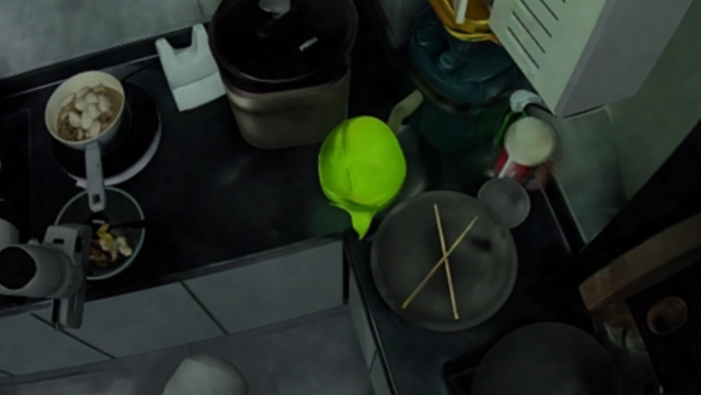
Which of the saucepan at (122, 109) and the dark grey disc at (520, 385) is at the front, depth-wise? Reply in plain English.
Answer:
Going with the dark grey disc.
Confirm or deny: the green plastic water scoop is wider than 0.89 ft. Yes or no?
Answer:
No
